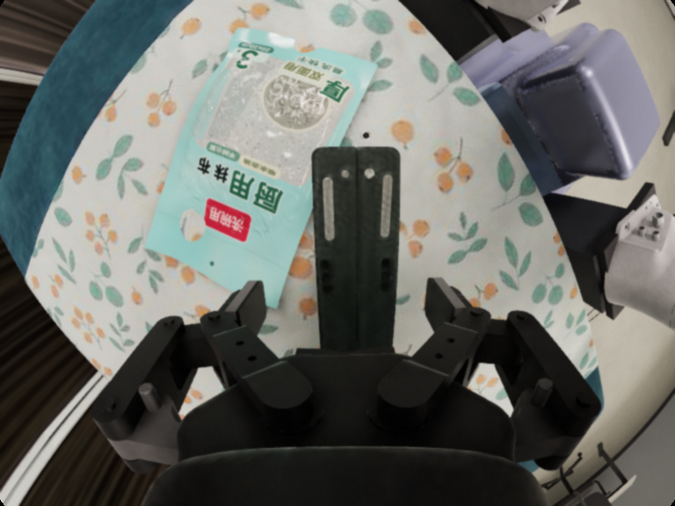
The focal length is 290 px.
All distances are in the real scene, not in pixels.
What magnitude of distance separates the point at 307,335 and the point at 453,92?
0.328 m

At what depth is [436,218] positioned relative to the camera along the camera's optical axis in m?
0.303

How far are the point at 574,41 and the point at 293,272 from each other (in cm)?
58.9

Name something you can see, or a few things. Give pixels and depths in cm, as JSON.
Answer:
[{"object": "teal cloth package", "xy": [257, 147], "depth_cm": 25.4}, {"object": "black folded stand", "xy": [341, 196], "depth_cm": 19.4}]

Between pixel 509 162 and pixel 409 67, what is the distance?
158 millimetres

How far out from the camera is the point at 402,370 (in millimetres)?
63

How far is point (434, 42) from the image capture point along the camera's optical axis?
0.246 meters

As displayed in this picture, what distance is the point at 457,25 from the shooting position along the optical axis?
0.277 m

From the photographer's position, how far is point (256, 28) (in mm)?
235

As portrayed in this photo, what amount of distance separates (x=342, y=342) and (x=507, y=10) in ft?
1.326

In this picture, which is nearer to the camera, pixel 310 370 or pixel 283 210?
pixel 310 370

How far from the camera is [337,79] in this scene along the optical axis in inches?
9.71

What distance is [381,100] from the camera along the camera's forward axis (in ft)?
0.870

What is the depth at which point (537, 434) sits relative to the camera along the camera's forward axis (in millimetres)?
50

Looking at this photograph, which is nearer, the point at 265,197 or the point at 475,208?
the point at 265,197

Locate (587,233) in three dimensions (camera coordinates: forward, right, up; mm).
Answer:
(374, 442, 35)

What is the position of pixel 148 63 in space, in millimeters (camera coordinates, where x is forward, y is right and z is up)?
(235, -222, 222)
